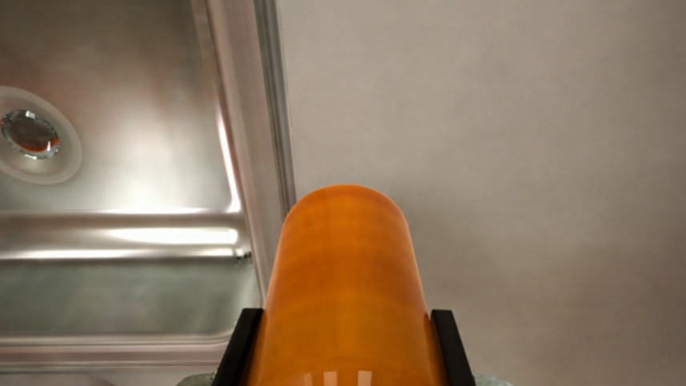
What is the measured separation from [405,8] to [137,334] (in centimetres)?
29.8

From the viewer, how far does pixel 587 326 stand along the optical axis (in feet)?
0.97

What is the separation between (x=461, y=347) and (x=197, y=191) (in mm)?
308

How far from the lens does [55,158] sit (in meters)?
0.37

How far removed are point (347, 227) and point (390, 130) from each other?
0.09 meters

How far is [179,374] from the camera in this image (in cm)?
33.5

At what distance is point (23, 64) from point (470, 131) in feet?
1.09

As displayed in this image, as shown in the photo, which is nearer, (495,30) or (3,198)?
(495,30)

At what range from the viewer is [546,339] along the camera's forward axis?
0.998ft

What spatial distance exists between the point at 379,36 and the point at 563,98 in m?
0.10

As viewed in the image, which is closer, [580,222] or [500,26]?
[500,26]

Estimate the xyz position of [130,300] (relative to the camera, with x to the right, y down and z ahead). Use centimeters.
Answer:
(-17.6, 9.0, 34.9)

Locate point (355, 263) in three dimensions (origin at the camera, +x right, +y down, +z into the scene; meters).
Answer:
(0.004, 0.022, 0.128)

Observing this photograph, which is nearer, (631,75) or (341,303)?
(341,303)

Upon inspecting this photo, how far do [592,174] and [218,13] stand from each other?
0.705ft

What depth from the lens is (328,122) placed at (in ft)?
0.71

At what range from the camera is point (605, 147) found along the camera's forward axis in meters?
0.22

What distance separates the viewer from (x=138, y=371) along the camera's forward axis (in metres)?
0.33

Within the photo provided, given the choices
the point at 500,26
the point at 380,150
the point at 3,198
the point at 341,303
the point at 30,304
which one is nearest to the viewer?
the point at 341,303

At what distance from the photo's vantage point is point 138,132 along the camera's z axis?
34.7 centimetres

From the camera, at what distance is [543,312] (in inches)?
11.37

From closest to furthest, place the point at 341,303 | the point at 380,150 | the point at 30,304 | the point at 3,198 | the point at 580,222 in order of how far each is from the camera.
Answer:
the point at 341,303 → the point at 380,150 → the point at 580,222 → the point at 30,304 → the point at 3,198

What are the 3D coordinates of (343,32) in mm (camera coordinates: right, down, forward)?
(0, -75, 194)
